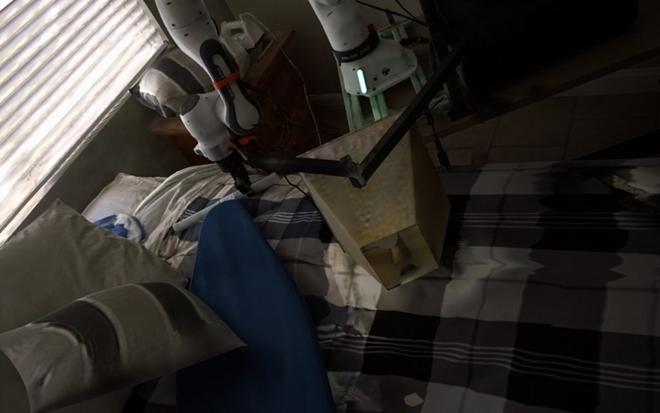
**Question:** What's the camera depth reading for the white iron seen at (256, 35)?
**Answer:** 8.1 ft

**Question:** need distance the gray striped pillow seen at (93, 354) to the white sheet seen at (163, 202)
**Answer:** 2.9 ft

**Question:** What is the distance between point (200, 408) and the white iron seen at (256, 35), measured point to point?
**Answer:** 5.7 ft

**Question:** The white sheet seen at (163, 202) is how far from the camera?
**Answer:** 6.0 ft

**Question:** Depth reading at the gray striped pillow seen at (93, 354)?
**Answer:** 3.3 ft

